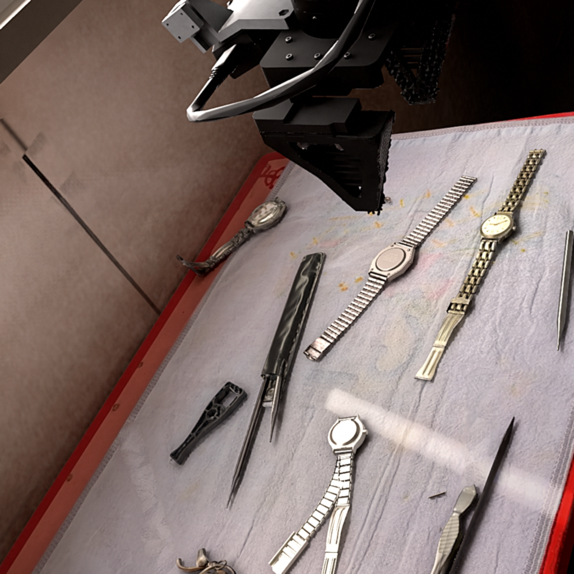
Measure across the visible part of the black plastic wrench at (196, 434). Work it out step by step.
Actual size: about 7.6 cm
Edges: (174, 461), (238, 386)
Size in pixels = sqrt((238 - 174)^2 + (461 - 386)^2) = 99 px
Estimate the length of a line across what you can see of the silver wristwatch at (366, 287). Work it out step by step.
Actual size: about 21.4 cm
Edges: (303, 353), (474, 177)
Size in pixels = sqrt((474 - 303)^2 + (353 - 177)^2) = 245 px
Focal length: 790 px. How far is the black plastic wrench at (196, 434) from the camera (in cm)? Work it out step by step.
Depth = focal length * actual size / size in pixels = 790 * 7.6 / 99 = 60.6 cm
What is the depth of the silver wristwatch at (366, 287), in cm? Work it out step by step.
Depth = focal length * actual size / size in pixels = 790 * 21.4 / 245 = 69.0 cm
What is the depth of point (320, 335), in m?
0.630
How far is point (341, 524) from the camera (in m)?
0.497
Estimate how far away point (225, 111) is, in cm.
35.5
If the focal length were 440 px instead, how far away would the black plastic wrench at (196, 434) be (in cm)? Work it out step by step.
Depth = focal length * actual size / size in pixels = 440 * 7.6 / 99 = 33.8 cm
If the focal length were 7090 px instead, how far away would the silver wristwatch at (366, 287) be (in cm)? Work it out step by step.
Depth = focal length * actual size / size in pixels = 7090 * 21.4 / 245 = 619.3 cm
